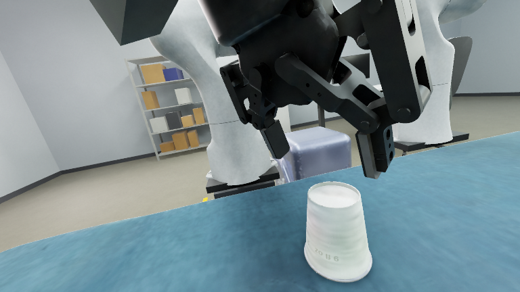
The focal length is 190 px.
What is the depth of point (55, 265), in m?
0.278
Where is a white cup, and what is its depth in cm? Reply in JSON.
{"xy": [340, 215], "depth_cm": 17.8}
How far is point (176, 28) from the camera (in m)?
0.330
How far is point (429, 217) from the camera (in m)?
0.251
